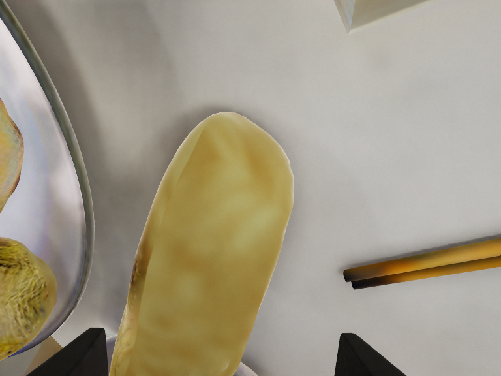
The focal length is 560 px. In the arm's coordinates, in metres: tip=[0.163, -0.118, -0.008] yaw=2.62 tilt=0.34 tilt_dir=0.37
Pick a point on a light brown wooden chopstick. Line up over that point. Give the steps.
Light brown wooden chopstick: at (490, 250)
Spot straight below the gripper: (237, 304)
Offset right in the image ≈ 0.062 m
Offset up in the image ≈ -0.009 m, ignoring height (the point only appears above the landing spot because of the viewpoint)
Image right, in the arm's axes = (cos(yaw), sin(yaw)) = (cos(2.62), sin(2.62)) = (-0.867, 0.498)
Image up, in the arm's axes = (-sin(yaw), cos(yaw)) = (-0.498, -0.867)
Move = offset right × image right + offset up × image up = 0.062 × (-0.867, 0.498) + (-0.009) × (-0.498, -0.867) = (-0.049, 0.039) m
Target = tip + move = (0.163, -0.118) + (-0.049, 0.039) = (0.114, -0.079) m
Distance to move = √((-0.049)² + 0.039²) = 0.063 m
Lined up before the move (within 0.02 m)? 0.063 ≥ 0.02, so no
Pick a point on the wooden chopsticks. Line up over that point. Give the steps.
Wooden chopsticks: at (377, 281)
Spot straight below the gripper: (237, 304)
Offset right in the image ≈ 0.035 m
Offset up in the image ≈ -0.029 m, ignoring height (the point only appears above the landing spot because of the viewpoint)
Image right, in the arm's axes = (cos(yaw), sin(yaw)) = (cos(2.62), sin(2.62)) = (-0.867, 0.498)
Image up, in the arm's axes = (-sin(yaw), cos(yaw)) = (-0.498, -0.867)
Move = offset right × image right + offset up × image up = 0.035 × (-0.867, 0.498) + (-0.029) × (-0.498, -0.867) = (-0.016, 0.043) m
Target = tip + move = (0.163, -0.118) + (-0.016, 0.043) = (0.147, -0.075) m
Distance to move = √((-0.016)² + 0.043²) = 0.046 m
Lined up before the move (within 0.02 m)? 0.046 ≥ 0.02, so no
